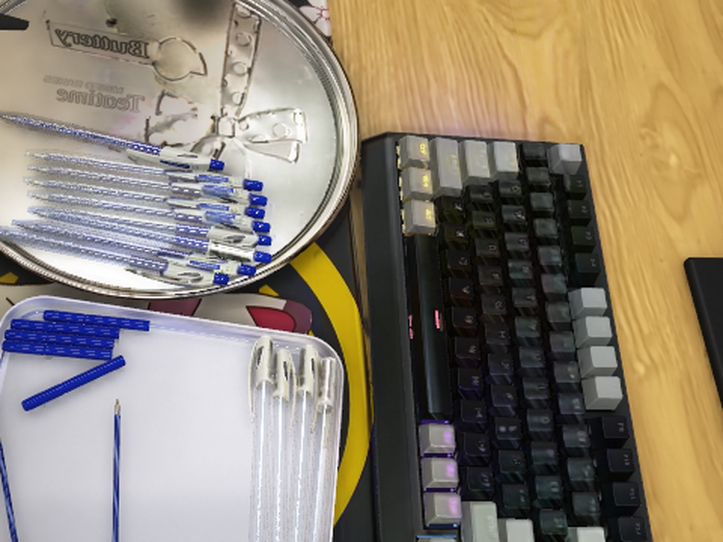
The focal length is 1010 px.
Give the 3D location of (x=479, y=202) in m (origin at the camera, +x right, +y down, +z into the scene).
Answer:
(0.072, -0.042, 0.617)

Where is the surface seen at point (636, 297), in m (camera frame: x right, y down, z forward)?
(0.178, 0.017, 0.652)

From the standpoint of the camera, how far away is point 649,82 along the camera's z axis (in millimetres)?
744

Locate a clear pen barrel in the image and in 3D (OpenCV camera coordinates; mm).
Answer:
(265, 360), at (-52, 49, 559)

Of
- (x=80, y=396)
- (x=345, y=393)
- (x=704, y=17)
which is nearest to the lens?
(x=80, y=396)

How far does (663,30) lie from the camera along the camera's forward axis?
77.2 cm

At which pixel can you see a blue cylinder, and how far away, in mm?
(57,337), 542 mm

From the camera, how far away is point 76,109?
618 mm

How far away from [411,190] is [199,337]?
0.507ft

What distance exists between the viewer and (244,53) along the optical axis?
66.6cm

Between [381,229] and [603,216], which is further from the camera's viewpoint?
[603,216]

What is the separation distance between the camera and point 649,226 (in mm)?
681

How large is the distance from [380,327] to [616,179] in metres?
0.217

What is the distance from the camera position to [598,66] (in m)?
0.739

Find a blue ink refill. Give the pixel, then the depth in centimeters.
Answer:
[116,422], 53.2 centimeters

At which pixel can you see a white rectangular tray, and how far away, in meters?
[64, 449], 0.522 meters

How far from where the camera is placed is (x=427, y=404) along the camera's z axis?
1.799ft

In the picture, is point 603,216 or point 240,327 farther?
point 603,216

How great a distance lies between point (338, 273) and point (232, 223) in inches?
2.72

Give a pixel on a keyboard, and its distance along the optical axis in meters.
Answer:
[506,425], 0.553 meters

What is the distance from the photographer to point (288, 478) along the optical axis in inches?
21.30

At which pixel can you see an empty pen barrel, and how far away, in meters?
(280, 402), 0.550 meters

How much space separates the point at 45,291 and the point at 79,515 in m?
0.127
